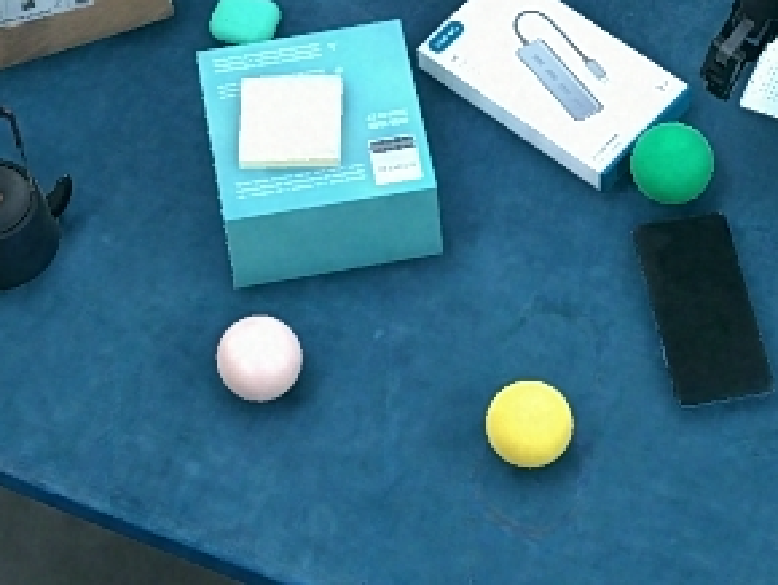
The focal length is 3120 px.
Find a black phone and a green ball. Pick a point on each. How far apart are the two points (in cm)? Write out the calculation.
Black phone: at (720, 309), depth ≈ 234.2 cm
Green ball: at (661, 148), depth ≈ 237.3 cm
Offset in the image plane ≈ 12.6 cm
Depth offset = 237.3 - 234.2 = 3.1 cm
Total distance = sqrt(offset in the image plane^2 + depth offset^2) = sqrt(12.6^2 + 3.1^2) = 13.0 cm
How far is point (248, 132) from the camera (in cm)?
235.7
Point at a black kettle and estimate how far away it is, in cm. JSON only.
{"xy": [30, 250], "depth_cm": 240.4}
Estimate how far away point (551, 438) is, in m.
2.246
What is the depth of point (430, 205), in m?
2.346
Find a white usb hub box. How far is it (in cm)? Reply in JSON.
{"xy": [545, 41], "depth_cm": 248.6}
